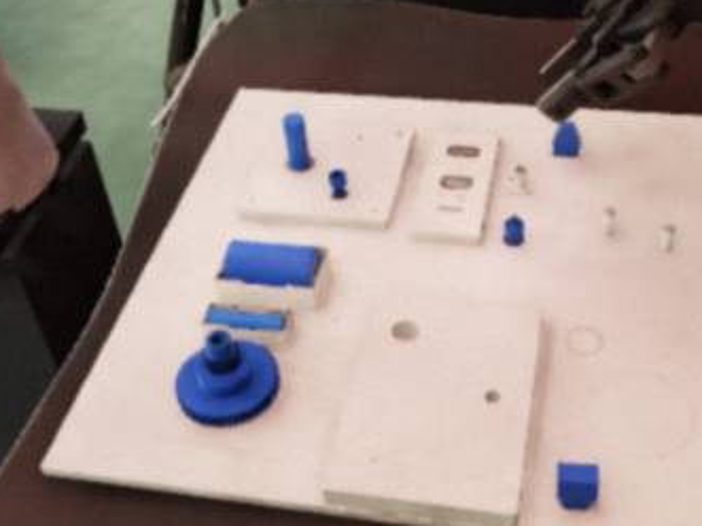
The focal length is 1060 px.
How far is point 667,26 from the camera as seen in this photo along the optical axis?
0.618 meters

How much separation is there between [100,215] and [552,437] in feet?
1.500

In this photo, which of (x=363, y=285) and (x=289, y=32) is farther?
(x=289, y=32)

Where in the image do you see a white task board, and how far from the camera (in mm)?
(418, 334), 643 mm

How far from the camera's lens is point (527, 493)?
1.870 feet

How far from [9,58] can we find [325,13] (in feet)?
5.281

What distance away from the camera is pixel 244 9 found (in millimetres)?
1017

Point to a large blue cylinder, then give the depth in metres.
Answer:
[278,264], 0.676 metres

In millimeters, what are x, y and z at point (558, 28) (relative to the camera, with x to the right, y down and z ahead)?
(182, -205, 912)

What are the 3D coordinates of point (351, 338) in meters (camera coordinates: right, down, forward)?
(0.000, 0.047, 0.664)

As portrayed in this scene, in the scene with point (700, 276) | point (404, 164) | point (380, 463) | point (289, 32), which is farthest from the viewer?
point (289, 32)

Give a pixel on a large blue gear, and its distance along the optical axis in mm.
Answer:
[191, 382], 636 mm

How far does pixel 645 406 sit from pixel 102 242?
0.488 metres

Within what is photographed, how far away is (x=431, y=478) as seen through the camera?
566mm

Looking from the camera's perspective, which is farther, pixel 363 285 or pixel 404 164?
pixel 404 164

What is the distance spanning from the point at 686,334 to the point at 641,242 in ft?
0.277

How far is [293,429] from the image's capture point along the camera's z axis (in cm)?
61.6

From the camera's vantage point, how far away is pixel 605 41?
649 mm

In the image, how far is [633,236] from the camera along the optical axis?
708 millimetres

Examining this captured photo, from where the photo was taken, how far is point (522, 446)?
0.576 metres
